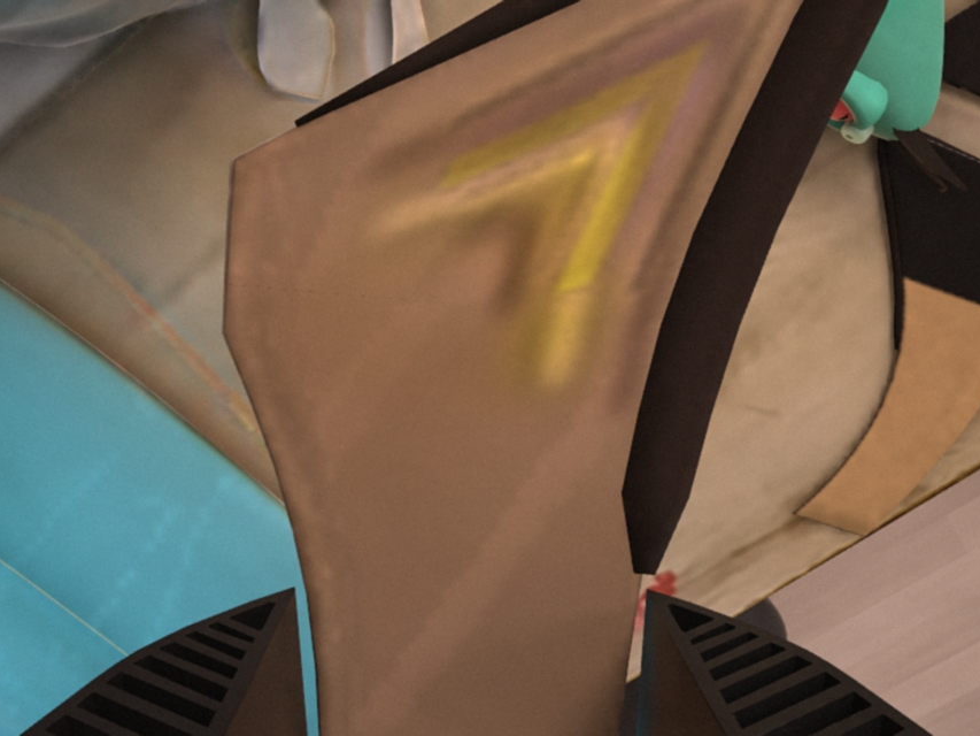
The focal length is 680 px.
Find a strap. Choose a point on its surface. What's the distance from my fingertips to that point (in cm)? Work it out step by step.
Where the fingertips would meet: pixel (471, 668), depth ~ 8.9 cm
Strap: pixel (964, 338), depth ~ 27.6 cm
Forward = object depth - fingertip depth = 27.6 - 8.9 = 18.7 cm
Right of the fingertips ~ 20.3 cm
Down from the fingertips ~ -5.1 cm
Straight-line distance = sqrt(forward**2 + right**2 + down**2) = sqrt(18.7**2 + 20.3**2 + (-5.1)**2) = 28.1 cm
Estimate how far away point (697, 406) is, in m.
0.075
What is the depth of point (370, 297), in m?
0.072
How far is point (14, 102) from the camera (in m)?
0.253
